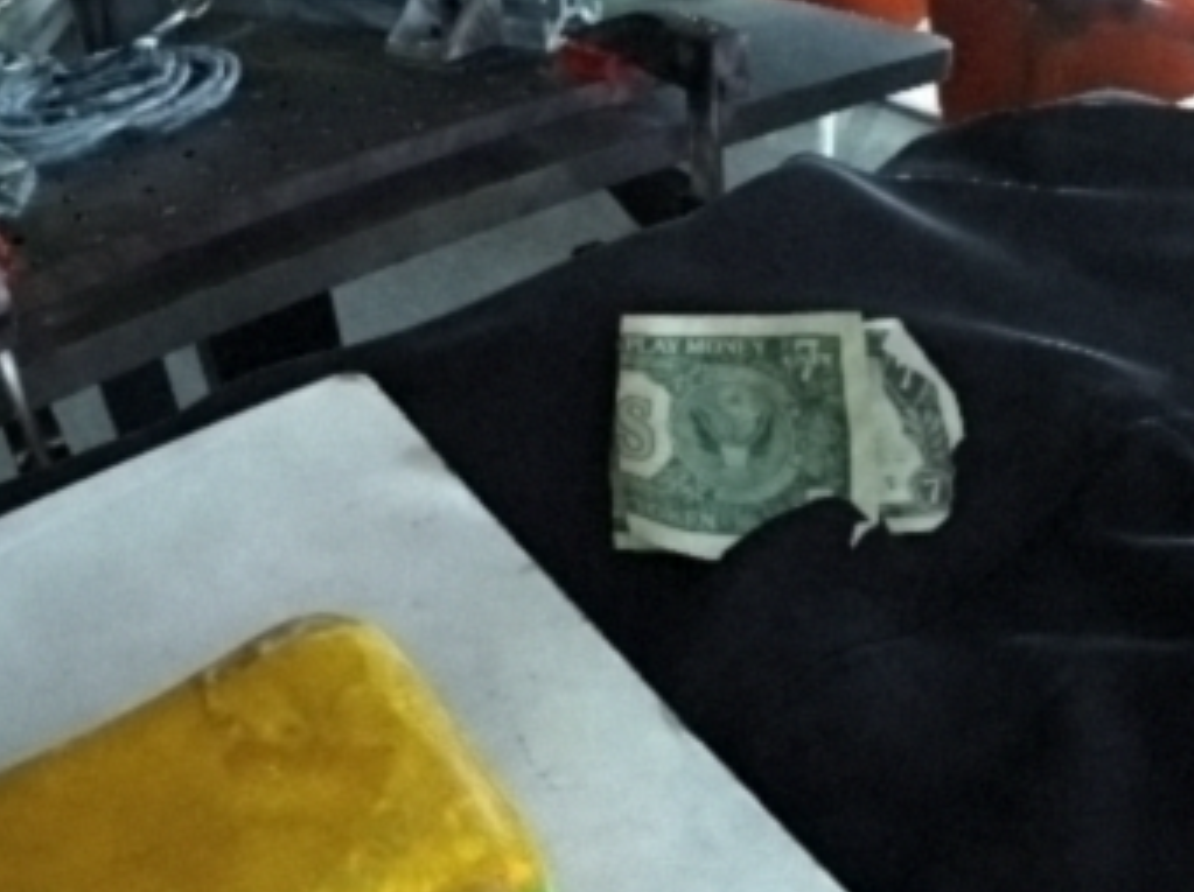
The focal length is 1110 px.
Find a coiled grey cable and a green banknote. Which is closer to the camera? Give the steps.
Coiled grey cable: pixel (152, 117), depth ≈ 41.3 cm
Green banknote: pixel (775, 425), depth ≈ 26.9 cm
Comparison: 26.9 < 41.3
Closer: green banknote
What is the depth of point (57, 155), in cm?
39.7
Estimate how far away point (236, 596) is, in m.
0.228
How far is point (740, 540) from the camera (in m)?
0.252
